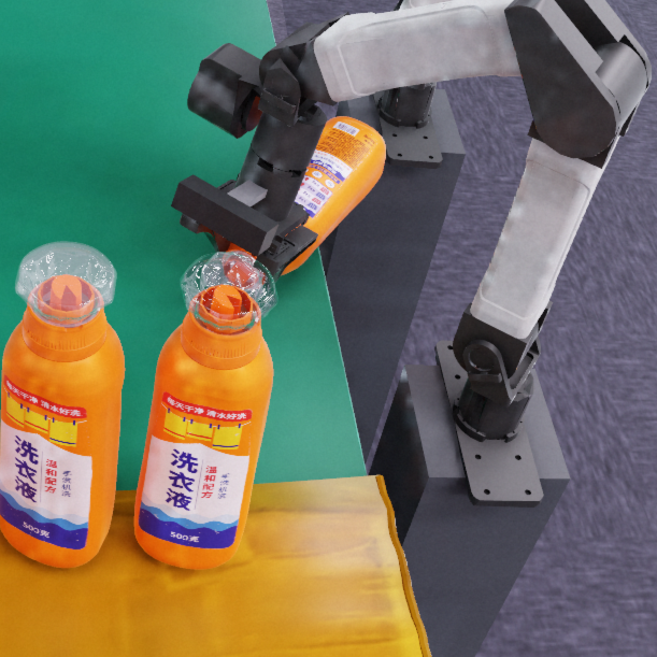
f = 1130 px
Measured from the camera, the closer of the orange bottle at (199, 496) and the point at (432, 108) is the orange bottle at (199, 496).
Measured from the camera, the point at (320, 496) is 1.009 metres away.
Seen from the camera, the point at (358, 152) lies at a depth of 1.249 metres.
